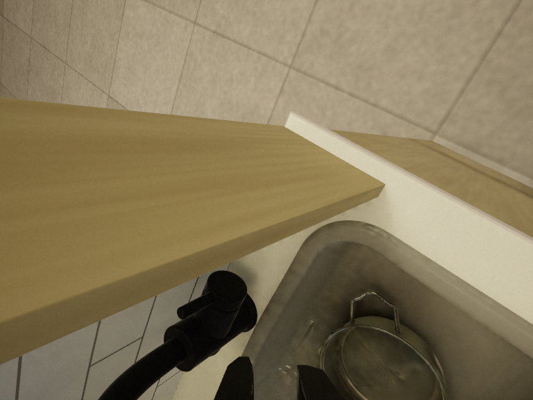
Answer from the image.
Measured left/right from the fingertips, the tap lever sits 27 millimetres to the left.
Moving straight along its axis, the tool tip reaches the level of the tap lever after 66 millimetres.
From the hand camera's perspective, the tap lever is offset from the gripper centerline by 19 millimetres up.
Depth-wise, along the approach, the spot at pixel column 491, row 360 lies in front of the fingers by 64 millimetres.
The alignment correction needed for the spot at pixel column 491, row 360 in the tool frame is 155 millimetres to the right and 35 millimetres down.
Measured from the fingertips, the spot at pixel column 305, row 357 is 178 millimetres away.
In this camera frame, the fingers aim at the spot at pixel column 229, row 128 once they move up.
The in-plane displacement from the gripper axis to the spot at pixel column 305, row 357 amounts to 35 millimetres to the right and 91 millimetres down.
